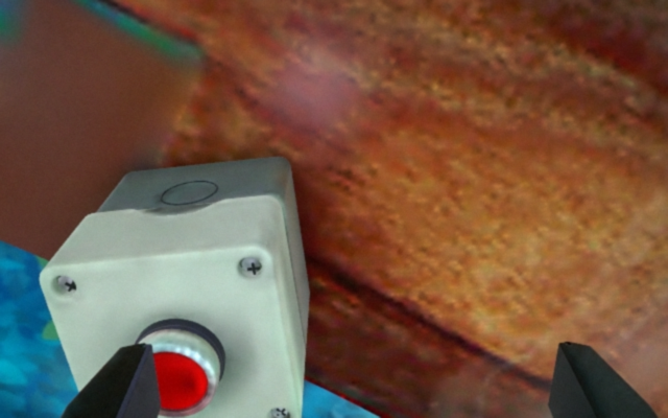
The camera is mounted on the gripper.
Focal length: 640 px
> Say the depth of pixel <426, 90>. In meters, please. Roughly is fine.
0.25 m
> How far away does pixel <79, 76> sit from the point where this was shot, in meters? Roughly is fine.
0.25 m
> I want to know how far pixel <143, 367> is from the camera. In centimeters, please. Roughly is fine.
14 cm
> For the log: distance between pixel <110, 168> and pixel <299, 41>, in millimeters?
95 mm
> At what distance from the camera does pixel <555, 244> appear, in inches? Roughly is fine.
11 in
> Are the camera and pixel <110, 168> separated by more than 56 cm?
no
